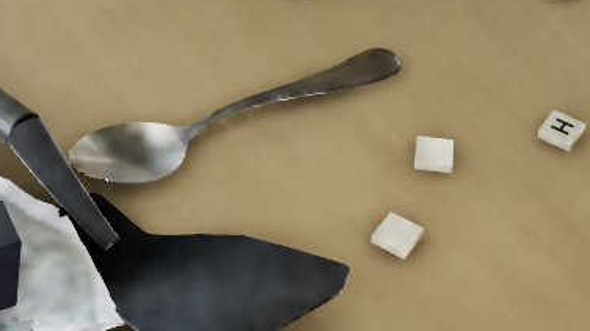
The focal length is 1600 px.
Question: What's the front-to-back distance from the black spatula at [211, 314] to the spoon at [121, 157], relative to the camera in mm?
Answer: 104

Question: Tell me the distance from the viewpoint to point [135, 115]. [mm]
Answer: 819

Question: Tell me the distance from the camera to point [568, 217]. [mm]
Answer: 790

Question: Need depth of point [80, 203] from the camera. [mm]
Answer: 749

Question: From the camera, how far is point [316, 105] in mm?
Answer: 833

Question: Please estimate how far point [256, 72] lies from the black spatula at [211, 314]. [mm]
Answer: 195

